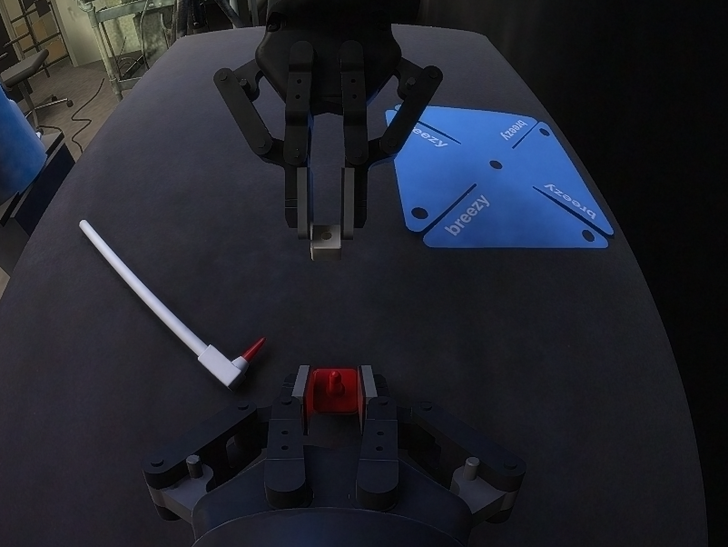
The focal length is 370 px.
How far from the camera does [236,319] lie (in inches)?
9.31

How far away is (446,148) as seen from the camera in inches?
13.83

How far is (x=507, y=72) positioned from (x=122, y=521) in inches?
26.78

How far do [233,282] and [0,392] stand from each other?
22.7 centimetres

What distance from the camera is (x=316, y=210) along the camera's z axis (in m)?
0.295

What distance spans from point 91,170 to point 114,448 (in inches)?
12.15

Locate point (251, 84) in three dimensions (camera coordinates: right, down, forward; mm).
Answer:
(-62, -106, 181)

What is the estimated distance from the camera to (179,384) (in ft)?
0.680

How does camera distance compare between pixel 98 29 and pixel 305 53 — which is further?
pixel 98 29

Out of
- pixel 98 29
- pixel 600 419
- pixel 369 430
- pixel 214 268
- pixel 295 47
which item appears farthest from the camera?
pixel 98 29

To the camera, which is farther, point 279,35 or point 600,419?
point 600,419

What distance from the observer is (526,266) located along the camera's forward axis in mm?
274

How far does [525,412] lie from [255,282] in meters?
0.204

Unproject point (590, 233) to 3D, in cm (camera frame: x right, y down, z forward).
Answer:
(21.3, -3.6, 30.0)

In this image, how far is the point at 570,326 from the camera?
245mm

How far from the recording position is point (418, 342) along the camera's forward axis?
0.235 m

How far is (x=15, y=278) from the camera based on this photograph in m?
0.237
